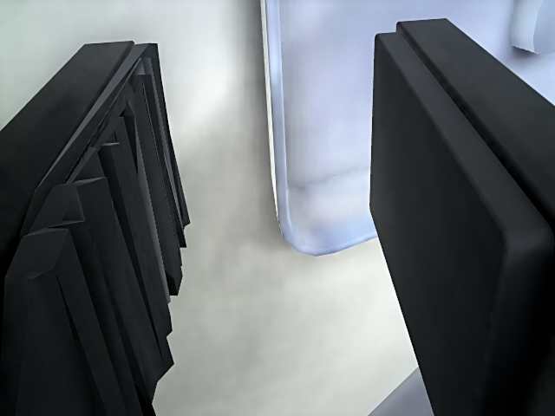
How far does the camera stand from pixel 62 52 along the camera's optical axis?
9.5 cm

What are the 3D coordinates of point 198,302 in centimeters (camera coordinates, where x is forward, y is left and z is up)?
(13.4, 1.9, -2.2)

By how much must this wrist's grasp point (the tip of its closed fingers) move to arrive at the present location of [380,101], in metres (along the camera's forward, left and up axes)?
(-0.008, -0.014, 0.003)

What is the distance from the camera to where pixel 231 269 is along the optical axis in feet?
0.441

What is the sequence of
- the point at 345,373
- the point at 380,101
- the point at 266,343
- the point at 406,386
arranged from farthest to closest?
the point at 406,386 > the point at 345,373 > the point at 266,343 > the point at 380,101

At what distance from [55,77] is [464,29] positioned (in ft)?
0.329

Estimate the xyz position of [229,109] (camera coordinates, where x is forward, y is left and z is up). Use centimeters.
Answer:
(11.5, 1.0, 2.0)

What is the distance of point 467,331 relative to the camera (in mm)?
43

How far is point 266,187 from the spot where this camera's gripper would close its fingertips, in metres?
0.049

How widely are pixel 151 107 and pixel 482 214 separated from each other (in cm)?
4.1

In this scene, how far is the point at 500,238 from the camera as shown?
0.035m

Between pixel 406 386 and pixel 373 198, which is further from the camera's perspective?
pixel 406 386

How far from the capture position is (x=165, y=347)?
62mm

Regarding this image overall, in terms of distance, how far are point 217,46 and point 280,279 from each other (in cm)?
6.2

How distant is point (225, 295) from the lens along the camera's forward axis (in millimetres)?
137

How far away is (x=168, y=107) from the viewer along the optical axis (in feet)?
0.355

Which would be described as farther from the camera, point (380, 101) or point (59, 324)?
point (380, 101)

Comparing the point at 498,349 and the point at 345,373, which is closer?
the point at 498,349

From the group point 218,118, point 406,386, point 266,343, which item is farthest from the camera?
point 406,386

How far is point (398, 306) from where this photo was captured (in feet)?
0.568

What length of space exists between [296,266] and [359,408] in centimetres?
7.2

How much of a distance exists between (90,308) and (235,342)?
110 millimetres

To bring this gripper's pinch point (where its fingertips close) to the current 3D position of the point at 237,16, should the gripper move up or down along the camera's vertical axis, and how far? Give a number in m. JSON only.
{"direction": "up", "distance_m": 0.026}

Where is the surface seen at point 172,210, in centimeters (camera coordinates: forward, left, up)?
(7.4, 1.4, 0.0)

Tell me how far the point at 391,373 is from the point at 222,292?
0.265 feet

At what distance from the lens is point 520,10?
134mm

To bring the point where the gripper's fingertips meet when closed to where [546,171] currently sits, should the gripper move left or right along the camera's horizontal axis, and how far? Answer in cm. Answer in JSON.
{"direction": "right", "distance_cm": 1.9}
